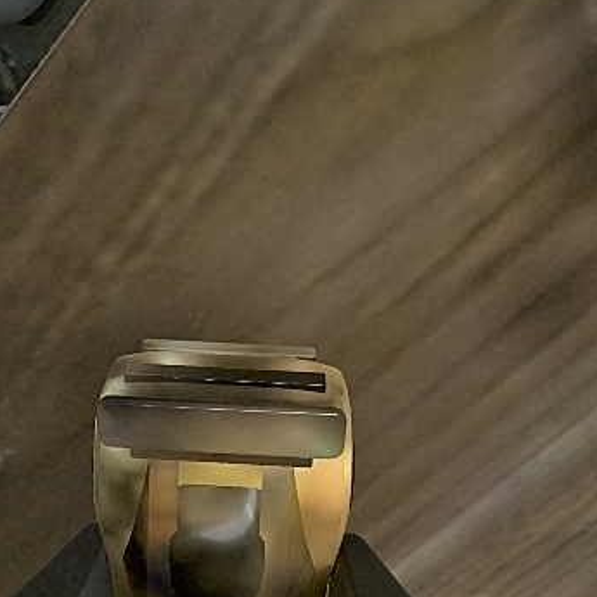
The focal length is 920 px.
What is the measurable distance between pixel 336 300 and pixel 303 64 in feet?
0.129

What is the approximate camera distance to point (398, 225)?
0.150 meters

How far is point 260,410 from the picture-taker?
0.290 ft

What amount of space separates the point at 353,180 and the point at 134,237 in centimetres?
3.6

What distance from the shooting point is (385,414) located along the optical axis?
6.54 inches

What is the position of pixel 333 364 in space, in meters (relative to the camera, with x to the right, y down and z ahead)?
(0.006, 0.012, 0.161)

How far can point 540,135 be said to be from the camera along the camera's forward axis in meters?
0.144

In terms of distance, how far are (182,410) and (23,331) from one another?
77mm

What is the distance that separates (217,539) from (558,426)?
9.2 cm

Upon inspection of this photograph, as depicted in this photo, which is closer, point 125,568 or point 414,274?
point 125,568

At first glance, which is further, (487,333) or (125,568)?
(487,333)

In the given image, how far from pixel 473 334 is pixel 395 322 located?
1.4 centimetres

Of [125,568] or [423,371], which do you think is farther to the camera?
[423,371]

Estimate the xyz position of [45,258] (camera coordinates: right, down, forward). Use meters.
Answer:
(-0.042, -0.007, 0.150)

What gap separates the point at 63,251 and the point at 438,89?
6.5cm

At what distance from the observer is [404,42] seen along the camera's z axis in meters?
0.137

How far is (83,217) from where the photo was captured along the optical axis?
5.78 inches

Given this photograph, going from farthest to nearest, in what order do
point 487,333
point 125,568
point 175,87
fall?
1. point 487,333
2. point 175,87
3. point 125,568

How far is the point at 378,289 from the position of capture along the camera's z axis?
6.10 inches

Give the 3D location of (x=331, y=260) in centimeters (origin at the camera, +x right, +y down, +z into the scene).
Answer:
(0.5, -0.6, 15.2)

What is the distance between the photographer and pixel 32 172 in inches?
5.64

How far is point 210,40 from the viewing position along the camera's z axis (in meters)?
0.136

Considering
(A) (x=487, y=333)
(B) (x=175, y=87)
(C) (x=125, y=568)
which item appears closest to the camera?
(C) (x=125, y=568)
